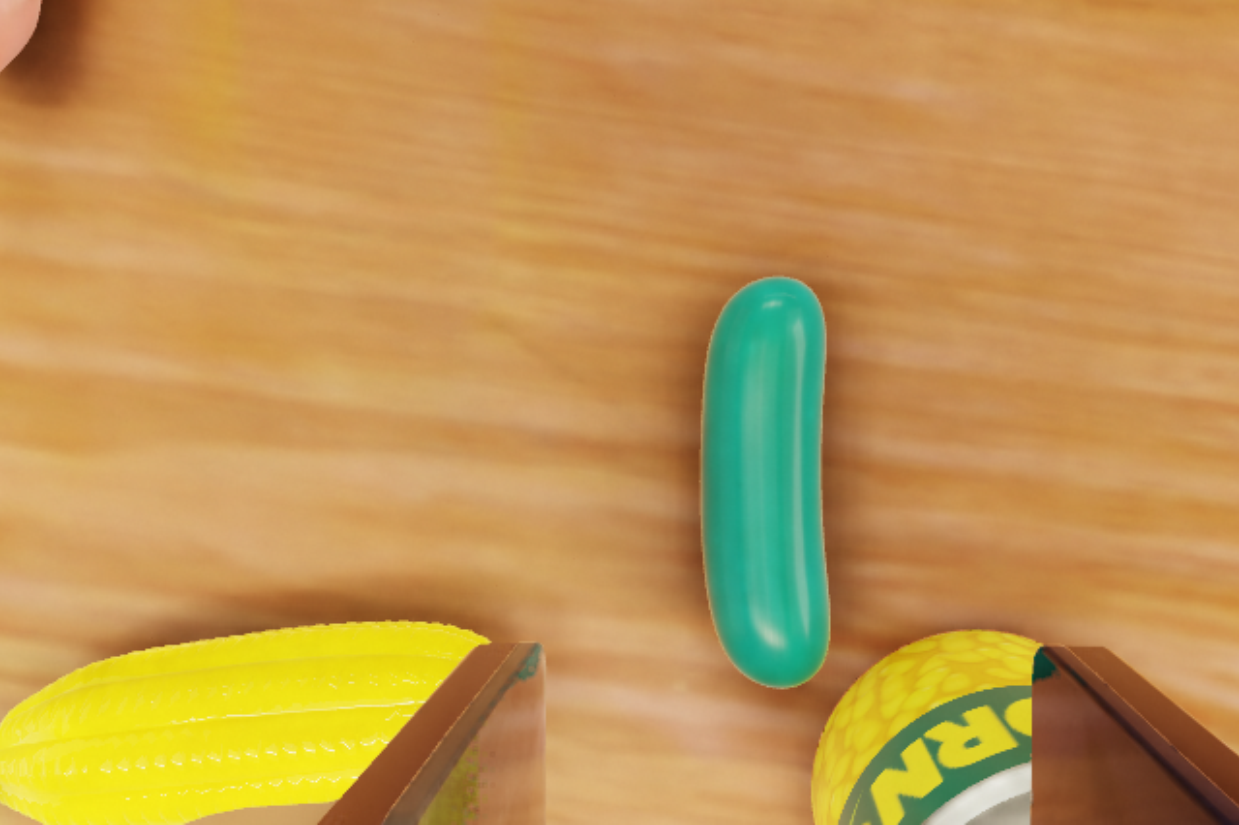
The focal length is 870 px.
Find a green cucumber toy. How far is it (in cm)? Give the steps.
Position in the image: (759, 405)
Endpoints: (761, 278), (767, 687)
Apparent size = √((767 − 761)² + (687 − 278)²) = 409 px
True size ≈ 7.0 cm
Depth = focal length × true size ÷ apparent size = 870 × 7.0 ÷ 409 = 14.9 cm
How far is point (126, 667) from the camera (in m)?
0.148
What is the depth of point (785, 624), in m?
0.148
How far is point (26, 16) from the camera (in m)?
0.149
